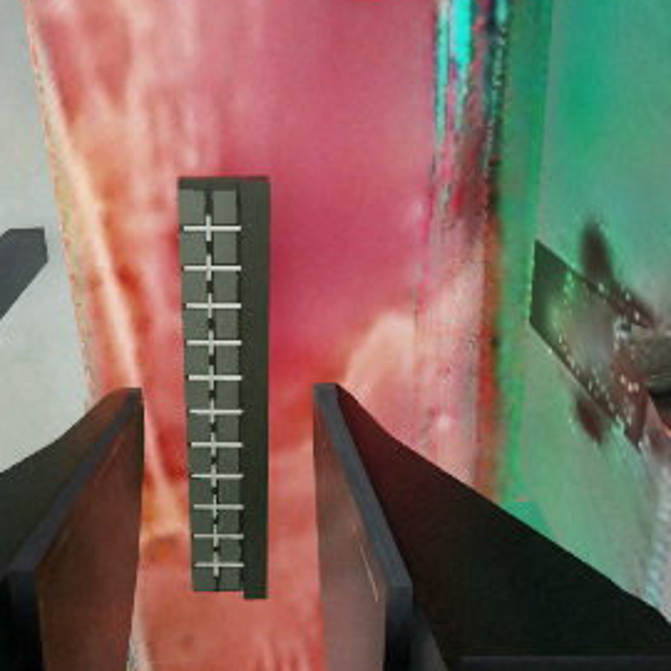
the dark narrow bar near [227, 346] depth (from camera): 0.141 m.
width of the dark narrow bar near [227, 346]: 0.017 m.
